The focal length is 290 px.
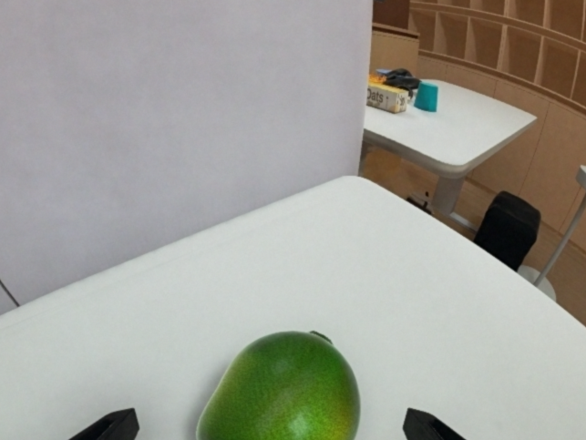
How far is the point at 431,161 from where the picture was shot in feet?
1.415

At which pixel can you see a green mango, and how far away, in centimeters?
(294,400), 8.8 centimeters

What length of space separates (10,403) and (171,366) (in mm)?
133

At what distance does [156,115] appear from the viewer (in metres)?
0.185

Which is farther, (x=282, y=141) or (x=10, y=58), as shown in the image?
(x=282, y=141)

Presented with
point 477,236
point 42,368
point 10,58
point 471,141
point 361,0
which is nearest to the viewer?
point 10,58

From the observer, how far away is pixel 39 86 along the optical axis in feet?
0.394

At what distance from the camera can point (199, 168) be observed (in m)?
0.230

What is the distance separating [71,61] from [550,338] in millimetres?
407

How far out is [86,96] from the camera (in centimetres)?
14.5

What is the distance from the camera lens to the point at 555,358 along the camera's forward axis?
14.7 cm

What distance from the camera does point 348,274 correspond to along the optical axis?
0.226m

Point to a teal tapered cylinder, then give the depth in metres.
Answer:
[426,95], 0.668 metres

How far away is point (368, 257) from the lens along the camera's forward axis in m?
0.242

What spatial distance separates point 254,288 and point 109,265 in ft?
0.429

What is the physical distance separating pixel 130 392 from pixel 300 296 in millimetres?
134

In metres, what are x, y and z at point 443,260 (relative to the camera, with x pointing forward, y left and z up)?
(0.239, -0.136, -0.036)

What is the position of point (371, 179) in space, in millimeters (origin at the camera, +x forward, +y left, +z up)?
(1828, -506, 258)

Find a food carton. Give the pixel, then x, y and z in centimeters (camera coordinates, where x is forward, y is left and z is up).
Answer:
(396, 96), at (59.9, -24.0, 28.2)

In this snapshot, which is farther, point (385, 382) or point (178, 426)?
point (385, 382)
